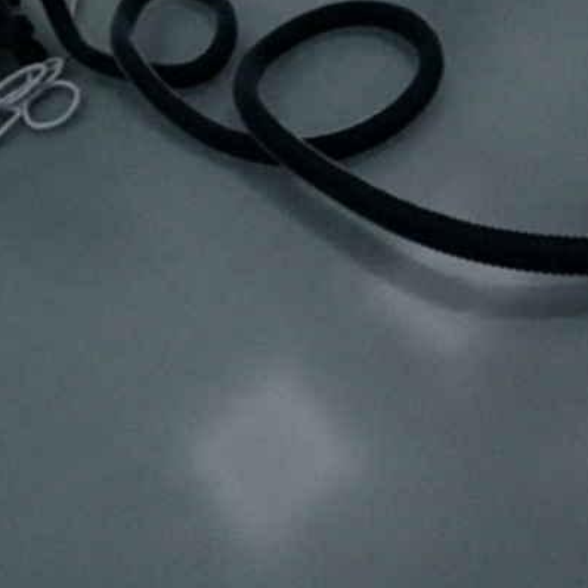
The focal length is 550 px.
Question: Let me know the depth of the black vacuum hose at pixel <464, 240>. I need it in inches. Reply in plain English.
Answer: Maybe 19.7in.

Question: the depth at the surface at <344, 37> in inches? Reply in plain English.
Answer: Roughly 33.3in.

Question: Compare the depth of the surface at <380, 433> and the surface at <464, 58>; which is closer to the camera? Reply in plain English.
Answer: That would be the surface at <380, 433>.

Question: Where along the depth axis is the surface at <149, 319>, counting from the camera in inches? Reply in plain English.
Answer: 25.5in from the camera.

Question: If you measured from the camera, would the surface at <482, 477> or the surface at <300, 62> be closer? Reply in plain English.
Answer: The surface at <482, 477> is the nearer one.

